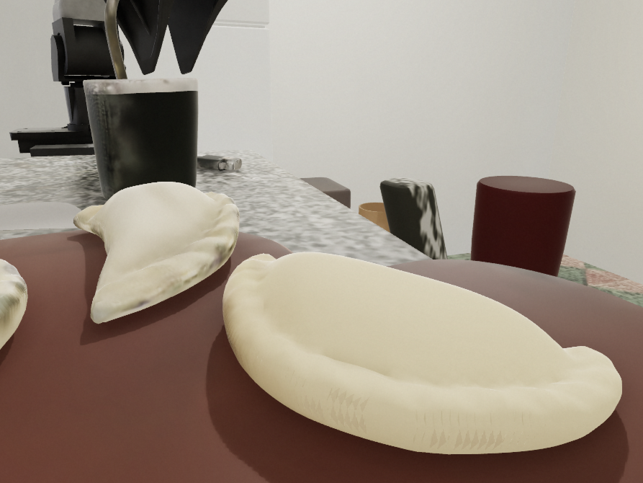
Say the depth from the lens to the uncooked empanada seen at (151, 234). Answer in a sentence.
The uncooked empanada seen at (151, 234) appears at a camera distance of 151 mm.
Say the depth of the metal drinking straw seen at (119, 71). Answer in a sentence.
The metal drinking straw seen at (119, 71) appears at a camera distance of 345 mm.
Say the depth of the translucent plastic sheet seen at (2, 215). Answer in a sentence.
The translucent plastic sheet seen at (2, 215) appears at a camera distance of 264 mm.
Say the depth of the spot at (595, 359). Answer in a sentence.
The spot at (595, 359) appears at a camera distance of 98 mm.
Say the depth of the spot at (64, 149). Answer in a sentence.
The spot at (64, 149) appears at a camera distance of 620 mm.
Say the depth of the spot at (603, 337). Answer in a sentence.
The spot at (603, 337) appears at a camera distance of 129 mm.
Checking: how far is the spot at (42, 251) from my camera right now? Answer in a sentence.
From the viewpoint of this photo, the spot at (42, 251) is 188 mm away.
